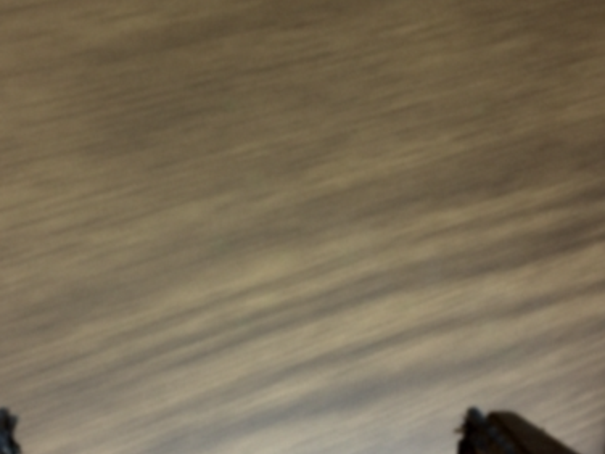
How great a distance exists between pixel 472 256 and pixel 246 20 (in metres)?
0.074

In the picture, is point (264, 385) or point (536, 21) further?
point (536, 21)

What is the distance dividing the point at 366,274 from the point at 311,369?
0.024 metres

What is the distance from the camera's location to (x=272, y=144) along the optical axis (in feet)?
0.688

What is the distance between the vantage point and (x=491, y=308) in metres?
0.233

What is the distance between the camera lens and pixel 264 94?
20.9 centimetres

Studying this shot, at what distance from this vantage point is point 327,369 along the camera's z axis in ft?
0.697

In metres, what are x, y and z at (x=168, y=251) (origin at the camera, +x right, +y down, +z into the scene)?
(-0.027, 0.005, 0.197)

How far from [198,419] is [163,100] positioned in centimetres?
6.4

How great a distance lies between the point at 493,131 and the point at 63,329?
0.110 meters

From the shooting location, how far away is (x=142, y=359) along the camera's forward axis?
193mm

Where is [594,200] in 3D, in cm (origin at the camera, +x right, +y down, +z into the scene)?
(7.0, -0.6, 24.9)

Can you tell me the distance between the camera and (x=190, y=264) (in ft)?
0.654

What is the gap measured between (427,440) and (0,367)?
9.6 centimetres

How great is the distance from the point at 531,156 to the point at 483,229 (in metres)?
0.022

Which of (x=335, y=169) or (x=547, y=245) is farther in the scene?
(x=547, y=245)

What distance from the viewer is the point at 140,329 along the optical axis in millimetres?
194

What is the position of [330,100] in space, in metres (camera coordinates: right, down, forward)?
(0.006, -0.027, 0.217)

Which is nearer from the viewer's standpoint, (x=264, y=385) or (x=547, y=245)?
(x=264, y=385)

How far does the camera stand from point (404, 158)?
0.737 ft

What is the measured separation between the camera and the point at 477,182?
23.3cm
